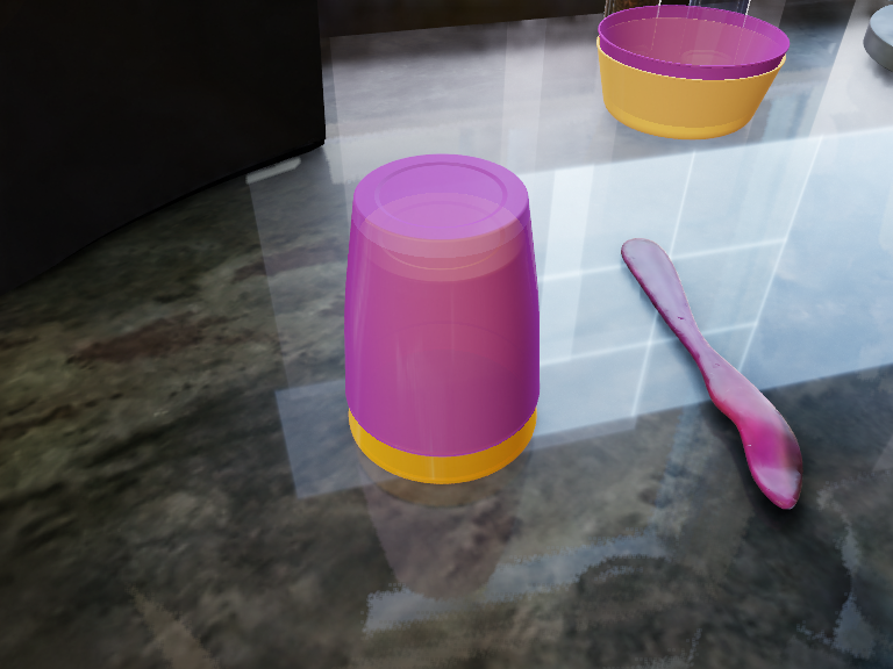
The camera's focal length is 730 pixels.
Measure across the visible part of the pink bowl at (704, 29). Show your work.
Actual size ≈ 12.2 cm
Edges: (598, 35), (788, 49)
Apparent size = sqrt((788 - 598)^2 + (49 - 35)^2) = 191 px
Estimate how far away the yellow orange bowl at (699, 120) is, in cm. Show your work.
Actual size ≈ 10.1 cm
Edges: (601, 84), (762, 100)
Apparent size = sqrt((762 - 601)^2 + (100 - 84)^2) = 162 px
Depth = focal length * actual size / apparent size = 730 * 10.1 / 162 = 45.5 cm
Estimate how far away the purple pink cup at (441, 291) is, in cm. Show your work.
Actual size ≈ 10.3 cm
Edges: (441, 153), (441, 456)
Apparent size = 456 - 153 = 303 px
Depth = focal length * actual size / apparent size = 730 * 10.3 / 303 = 24.8 cm
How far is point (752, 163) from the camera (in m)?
0.45
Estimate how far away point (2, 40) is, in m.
0.39
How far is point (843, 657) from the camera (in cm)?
21.4
